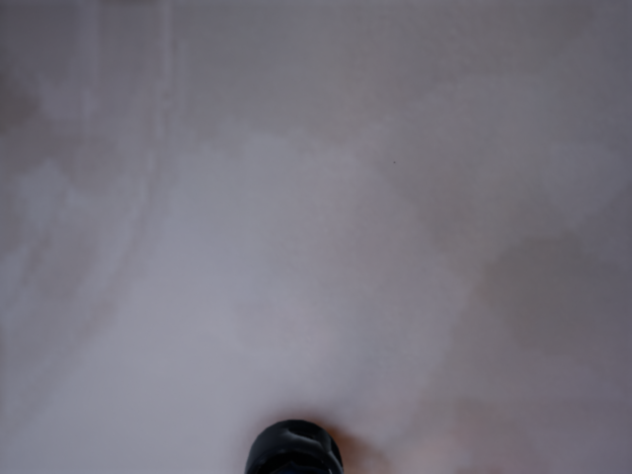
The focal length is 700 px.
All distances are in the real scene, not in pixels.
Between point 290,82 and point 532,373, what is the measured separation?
2.54 inches

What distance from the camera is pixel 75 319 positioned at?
0.119 meters

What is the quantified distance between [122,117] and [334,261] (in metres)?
0.042

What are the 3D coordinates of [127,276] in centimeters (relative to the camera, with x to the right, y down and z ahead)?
(-3.2, 0.7, 11.7)

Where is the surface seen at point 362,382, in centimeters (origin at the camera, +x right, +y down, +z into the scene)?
(0.8, 2.5, 12.1)

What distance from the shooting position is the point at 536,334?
0.394 ft

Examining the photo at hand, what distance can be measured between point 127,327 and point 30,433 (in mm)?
26

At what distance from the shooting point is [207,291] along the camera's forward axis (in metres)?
0.118

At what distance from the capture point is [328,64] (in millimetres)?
113

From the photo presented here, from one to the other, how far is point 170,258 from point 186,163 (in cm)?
1.6

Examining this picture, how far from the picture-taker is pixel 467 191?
11.6cm

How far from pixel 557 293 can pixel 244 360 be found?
0.179 feet

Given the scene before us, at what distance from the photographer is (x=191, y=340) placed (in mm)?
119

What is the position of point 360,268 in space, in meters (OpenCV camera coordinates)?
(0.008, 0.005, 0.118)

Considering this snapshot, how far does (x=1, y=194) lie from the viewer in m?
0.117

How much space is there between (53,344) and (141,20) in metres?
0.056

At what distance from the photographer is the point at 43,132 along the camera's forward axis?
0.379 ft

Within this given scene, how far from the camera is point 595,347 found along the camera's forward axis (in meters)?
0.121
